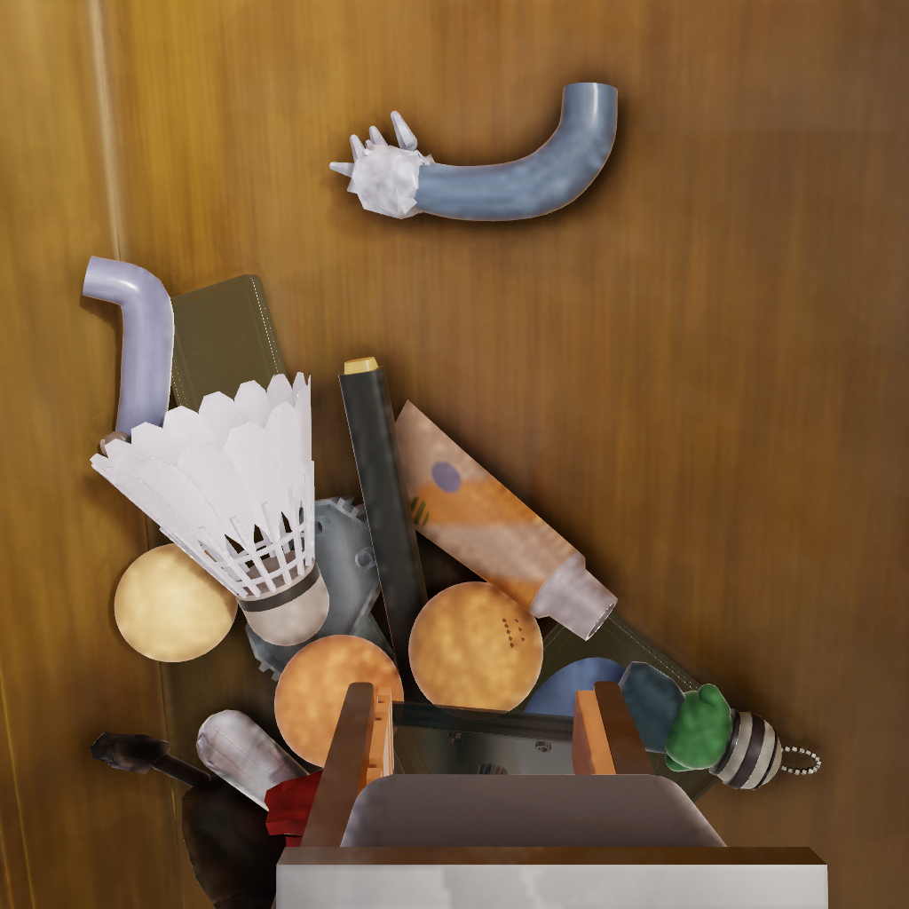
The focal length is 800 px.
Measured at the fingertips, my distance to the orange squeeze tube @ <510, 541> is 89 millimetres.
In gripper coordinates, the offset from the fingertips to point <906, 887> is 120 millimetres to the right, 101 millimetres down and 54 millimetres forward.
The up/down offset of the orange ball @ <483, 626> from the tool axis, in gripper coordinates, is 30 millimetres down.
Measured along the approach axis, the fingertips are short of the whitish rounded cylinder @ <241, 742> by 110 millimetres.
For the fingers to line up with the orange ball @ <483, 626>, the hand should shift 3 millimetres to the right.
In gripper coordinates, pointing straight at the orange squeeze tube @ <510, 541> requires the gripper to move down.
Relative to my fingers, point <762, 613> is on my right.
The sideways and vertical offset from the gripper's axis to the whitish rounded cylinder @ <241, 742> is 77 millimetres to the left and 99 millimetres down.
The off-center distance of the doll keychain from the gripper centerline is 54 millimetres to the right.
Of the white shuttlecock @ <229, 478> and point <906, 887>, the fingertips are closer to the white shuttlecock.
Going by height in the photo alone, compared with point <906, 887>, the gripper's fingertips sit higher.
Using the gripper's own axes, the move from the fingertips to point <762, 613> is 79 millimetres to the right, 30 millimetres down and 80 millimetres forward.
